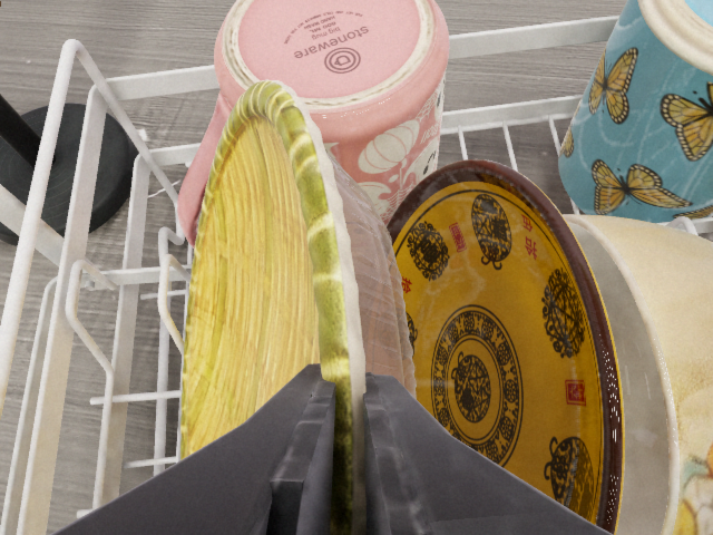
**Question:** Check whether the white dish rack near [106, 280] lies right of the TCP.
(A) No
(B) Yes
**Answer:** (A)

**Question:** Are my finger tips less than 3 in off from the white wire dish rack near [80, 205]?
(A) Yes
(B) No
**Answer:** (B)

**Question:** Tell me whether the jaws would still fall short of the white dish rack near [106, 280] once pushed 10 in along their axis.
(A) No
(B) Yes
**Answer:** (A)

